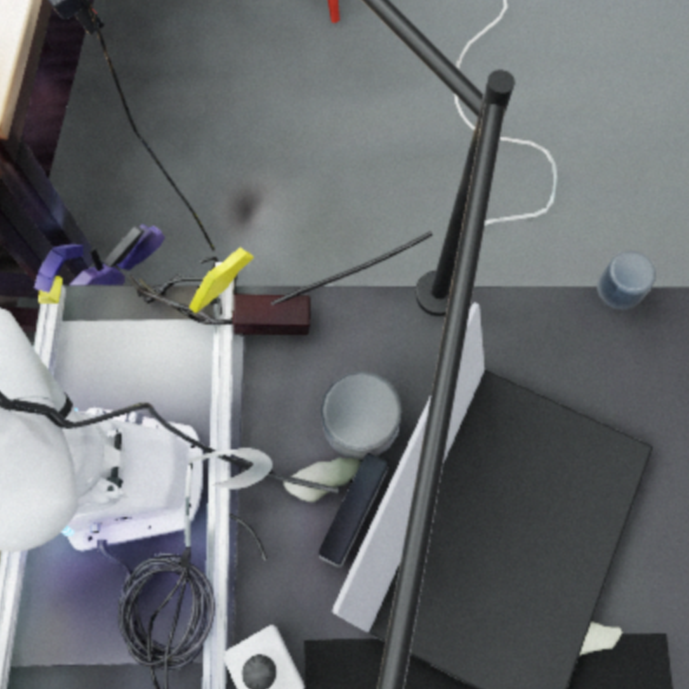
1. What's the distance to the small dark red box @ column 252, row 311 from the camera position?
about 128.6cm
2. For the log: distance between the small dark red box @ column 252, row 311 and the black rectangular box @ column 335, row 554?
about 34.9cm
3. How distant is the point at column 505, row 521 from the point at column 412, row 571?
about 54.3cm
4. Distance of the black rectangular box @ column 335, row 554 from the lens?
about 119.0cm
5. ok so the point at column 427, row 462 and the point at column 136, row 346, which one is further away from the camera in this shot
the point at column 136, row 346
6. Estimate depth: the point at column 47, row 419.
about 91.2cm
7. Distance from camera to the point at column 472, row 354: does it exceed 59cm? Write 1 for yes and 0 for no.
1
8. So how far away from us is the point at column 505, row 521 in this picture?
about 123.3cm
